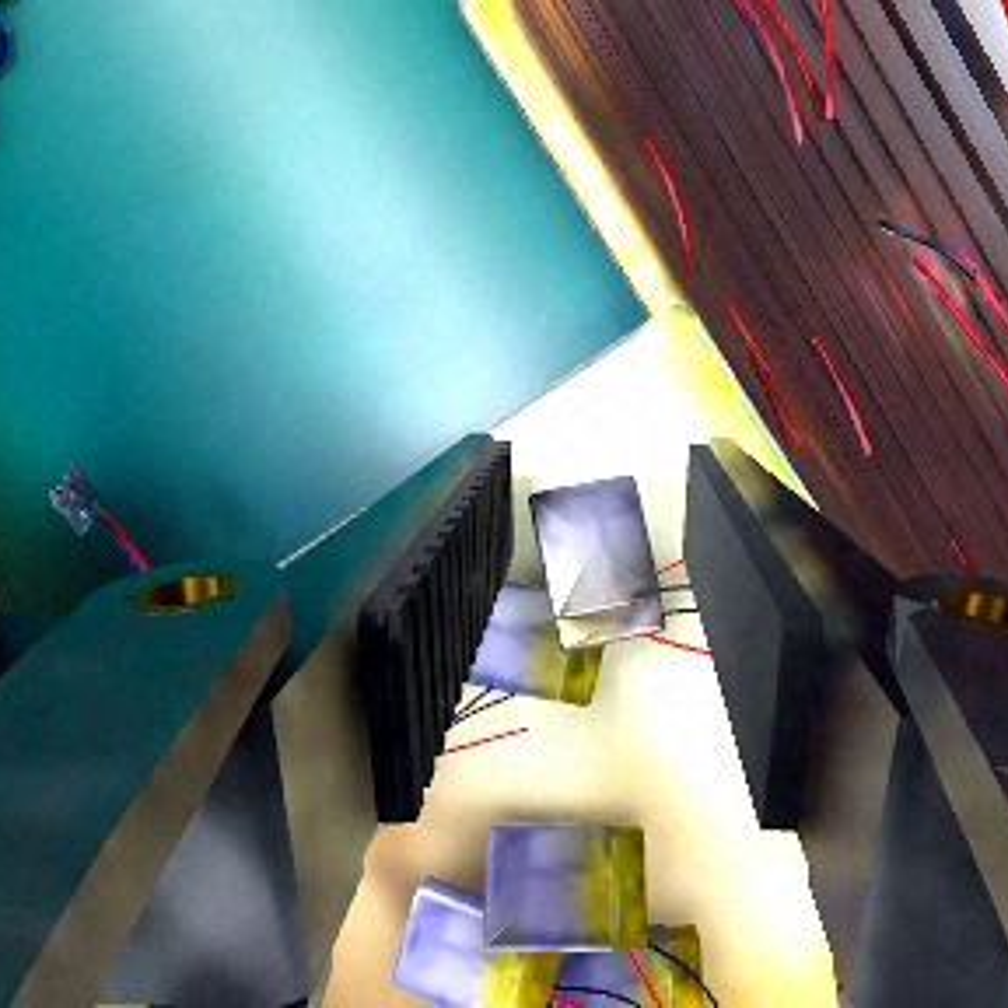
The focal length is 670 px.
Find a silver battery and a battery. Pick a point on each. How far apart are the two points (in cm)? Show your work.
Silver battery: at (589, 547), depth ≈ 11.8 cm
Battery: at (589, 897), depth ≈ 11.9 cm
Offset in the image plane ≈ 6.2 cm
Depth offset = 11.9 - 11.8 = 0.1 cm
Straight-line distance = sqrt(offset in the image plane^2 + depth offset^2) = sqrt(6.2^2 + 0.1^2) = 6.2 cm
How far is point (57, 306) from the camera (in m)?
0.16
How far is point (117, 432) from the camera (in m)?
0.16
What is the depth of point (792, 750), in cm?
5.3
